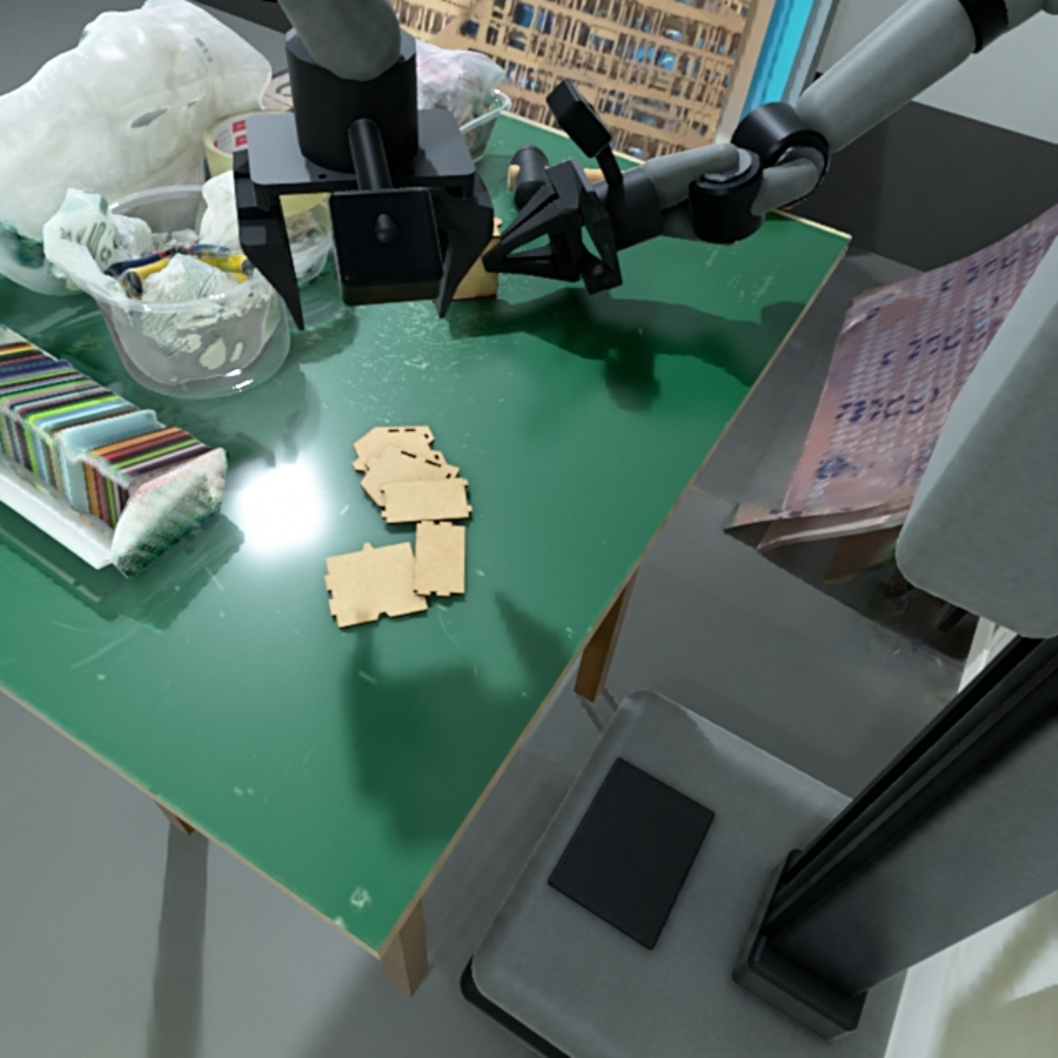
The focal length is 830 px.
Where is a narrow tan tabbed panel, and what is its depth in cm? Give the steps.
Pixel: (438, 558)
Endpoints: (415, 559), (464, 559)
Size in pixels = 464 − 415 = 49 px
True size ≈ 3.1 cm
Depth = focal length × true size ÷ size in pixels = 830 × 3.1 ÷ 49 = 52.5 cm
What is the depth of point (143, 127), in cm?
61.7
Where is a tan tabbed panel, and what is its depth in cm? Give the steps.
Pixel: (372, 575)
Endpoints: (328, 591), (414, 573)
Size in pixels = √((414 − 328)² + (591 − 573)²) = 88 px
True size ≈ 5.4 cm
Depth = focal length × true size ÷ size in pixels = 830 × 5.4 ÷ 88 = 50.9 cm
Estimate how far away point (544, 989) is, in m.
0.975
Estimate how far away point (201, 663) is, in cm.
47.5
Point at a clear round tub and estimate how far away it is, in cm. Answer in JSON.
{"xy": [196, 365], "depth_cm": 58.1}
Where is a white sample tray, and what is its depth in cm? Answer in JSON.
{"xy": [167, 511], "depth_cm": 50.4}
